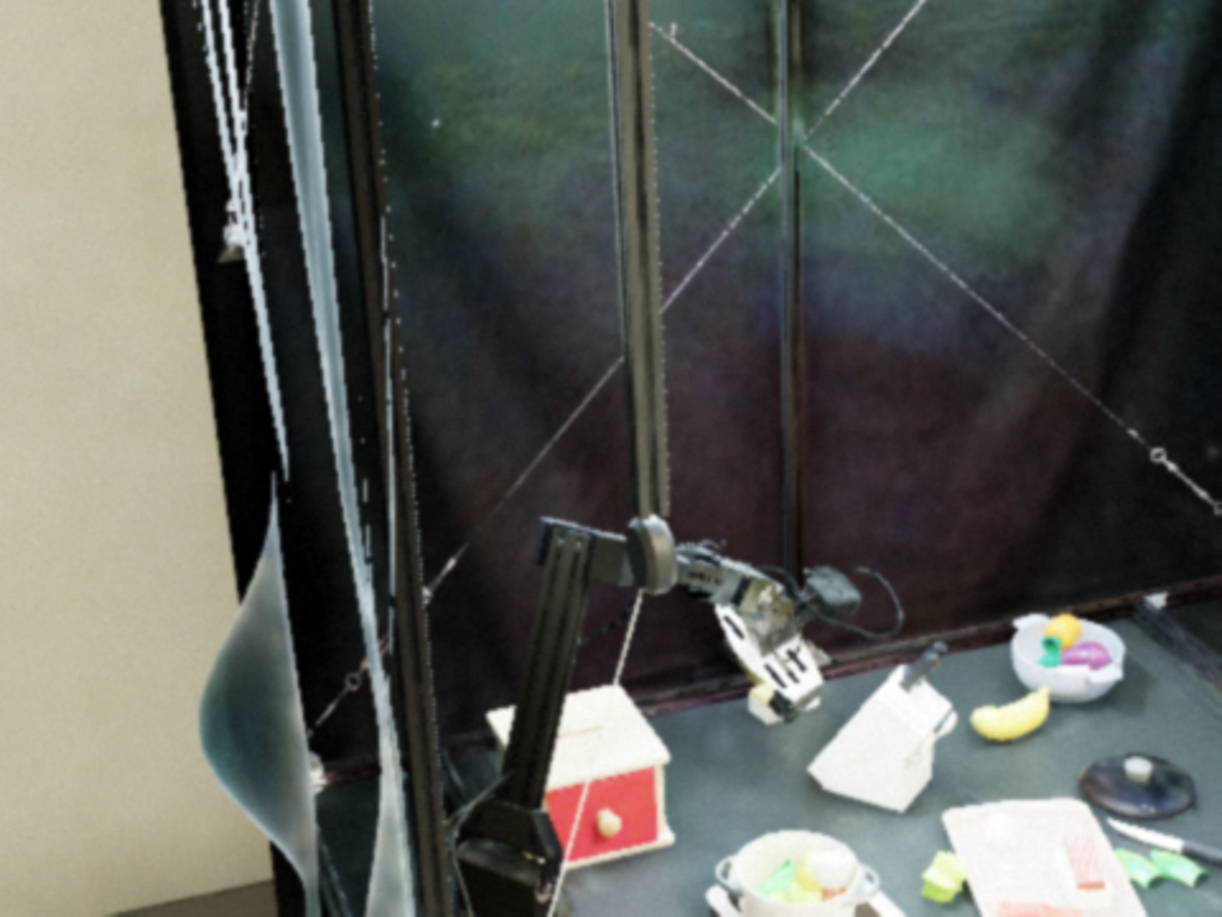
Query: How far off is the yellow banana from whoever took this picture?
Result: 8 feet
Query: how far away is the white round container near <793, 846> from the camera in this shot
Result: 7 feet
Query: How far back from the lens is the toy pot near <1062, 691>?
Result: 8 feet
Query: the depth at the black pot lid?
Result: 7 feet
